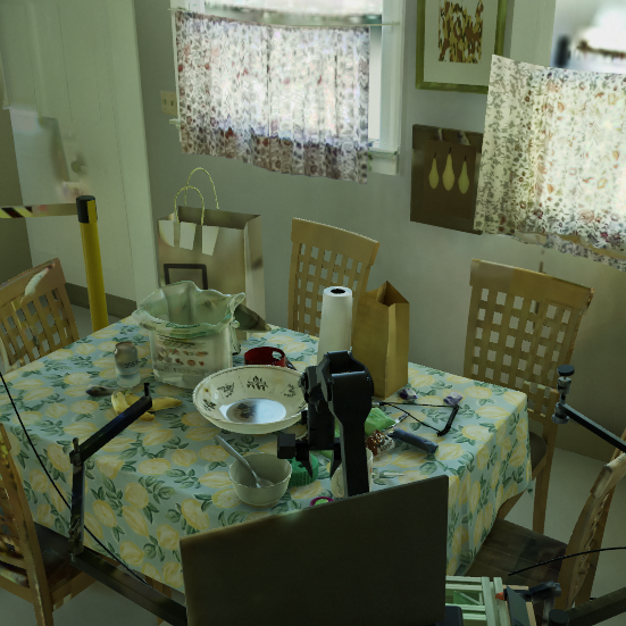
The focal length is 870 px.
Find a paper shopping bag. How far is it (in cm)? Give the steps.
Pixel: (228, 264)
Endpoints: (159, 247), (262, 242)
Apparent size = √((262 − 159)² + (247 − 242)²) = 103 px
Physical size ≈ 32.8 cm
Distance = focal length × physical size ÷ apparent size = 870 × 32.8 ÷ 103 = 277.0 cm
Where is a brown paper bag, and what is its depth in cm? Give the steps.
Pixel: (385, 324)
Endpoints: (380, 286), (380, 398)
Apparent size = 398 − 286 = 112 px
Physical size ≈ 31.5 cm
Distance = focal length × physical size ÷ apparent size = 870 × 31.5 ÷ 112 = 244.7 cm
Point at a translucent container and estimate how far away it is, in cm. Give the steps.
Pixel: (183, 344)
Endpoints: (152, 361), (239, 293)
Apparent size = √((239 − 152)² + (361 − 293)²) = 110 px
Physical size ≈ 31.9 cm
Distance = focal length × physical size ÷ apparent size = 870 × 31.9 ÷ 110 = 252.3 cm
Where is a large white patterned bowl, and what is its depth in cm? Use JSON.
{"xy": [265, 390], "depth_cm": 242.8}
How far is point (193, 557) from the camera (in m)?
1.037
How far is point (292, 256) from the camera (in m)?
3.321
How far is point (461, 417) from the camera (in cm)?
233.4
